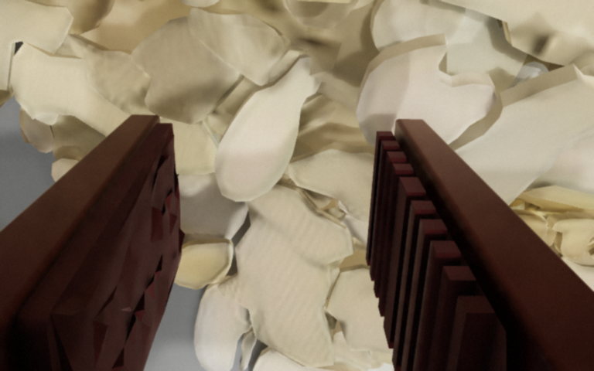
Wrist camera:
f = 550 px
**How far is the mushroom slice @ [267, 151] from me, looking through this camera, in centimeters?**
11.7 centimeters

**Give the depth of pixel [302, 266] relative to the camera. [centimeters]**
15.4 centimeters

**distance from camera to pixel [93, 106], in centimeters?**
14.0 centimeters

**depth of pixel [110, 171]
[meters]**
0.056 meters

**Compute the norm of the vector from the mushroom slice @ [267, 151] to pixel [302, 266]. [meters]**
0.049 meters

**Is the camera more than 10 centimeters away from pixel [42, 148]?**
yes

